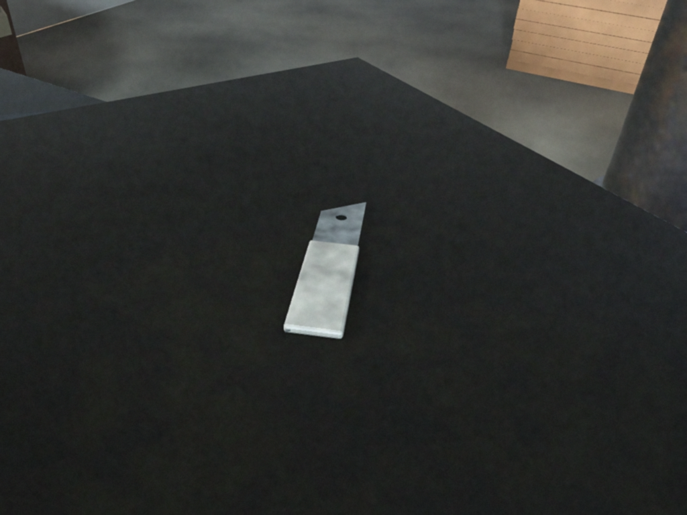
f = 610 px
Prompt: The utility knife blade near (329, 264) — depth? Give it in centimetres.
Response: Roughly 22.5 cm

Prompt: How far does pixel (461, 420) lie from the point of view of this shot? Give it in centimetres.
Response: Roughly 17.4 cm

Prompt: So how far away from us is pixel (147, 265) in this picture? Give it in centimetres.
Response: Roughly 22.5 cm

Prompt: Which of these is closer to the viewer: pixel (172, 192) or pixel (149, 128)?
Response: Pixel (172, 192)

Prompt: Has pixel (550, 237) got more than 40 cm of space between it and the camera? Answer yes or no.
Response: No

Prompt: Could you tell me how far apart pixel (45, 326) and the utility knife blade near (329, 264) really are? Give it in centimetres.
Response: Roughly 9.7 cm

Prompt: Order pixel (7, 145) and pixel (45, 326) by distance to the camera: which is closest?
Response: Pixel (45, 326)

